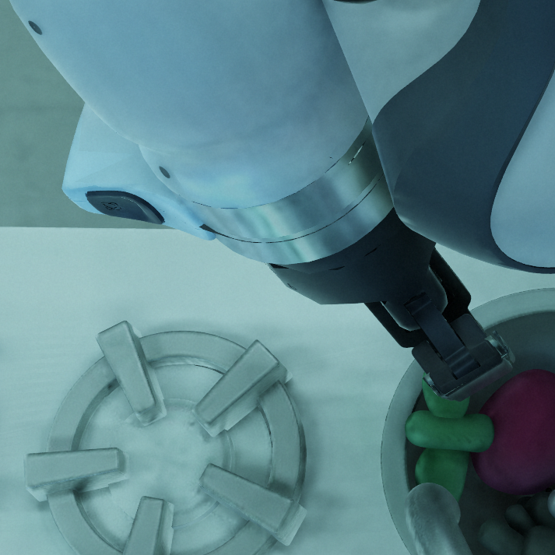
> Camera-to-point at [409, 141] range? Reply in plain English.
Looks like 45.0 cm.
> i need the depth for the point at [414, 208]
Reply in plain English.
Roughly 46.5 cm from the viewpoint.
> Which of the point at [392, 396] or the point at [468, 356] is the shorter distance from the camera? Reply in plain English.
The point at [468, 356].
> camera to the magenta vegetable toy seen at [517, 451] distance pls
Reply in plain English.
The magenta vegetable toy seen at [517, 451] sits about 83.7 cm away.
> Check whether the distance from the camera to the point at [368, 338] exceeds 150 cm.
no
